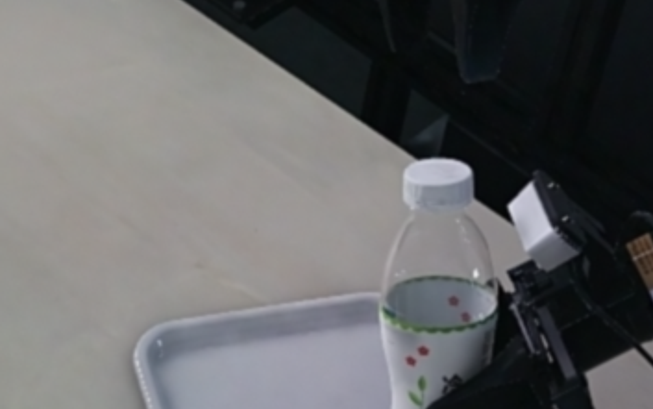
The extra depth of the surface at 337,317 over the surface at 467,326 is 0.22 metres.
The white bottle cap @ 431,178 appears at a camera distance of 1.22 metres.
By my estimate, the surface at 369,87 is 1.95 metres from the camera.
As for the surface at 446,328 and the surface at 626,30, the farther away is the surface at 626,30.
Looking through the camera, the surface at 80,17 is about 1.63 metres away.
The surface at 337,317 lies at a distance from the white bottle cap @ 431,178 of about 0.26 metres.
